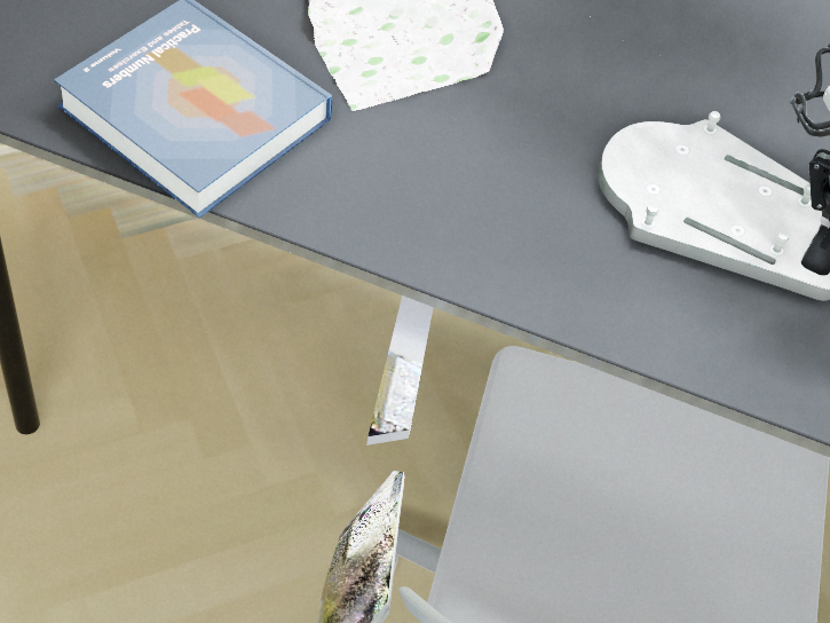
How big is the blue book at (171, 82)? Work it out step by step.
Physical size ≈ 23.9 cm
Endpoints: (116, 39), (273, 163)
Size in the image = √((273 - 116)² + (163 - 39)²) = 200 px
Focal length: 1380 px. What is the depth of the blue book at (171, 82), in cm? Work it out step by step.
Distance from the camera = focal length · physical size / size in the image = 1380 · 23.9 / 200 = 164.9 cm
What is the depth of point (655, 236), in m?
1.450
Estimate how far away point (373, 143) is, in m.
1.554
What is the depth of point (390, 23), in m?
1.680
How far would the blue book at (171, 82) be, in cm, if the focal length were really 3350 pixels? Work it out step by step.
Distance from the camera = focal length · physical size / size in the image = 3350 · 23.9 / 200 = 400.3 cm
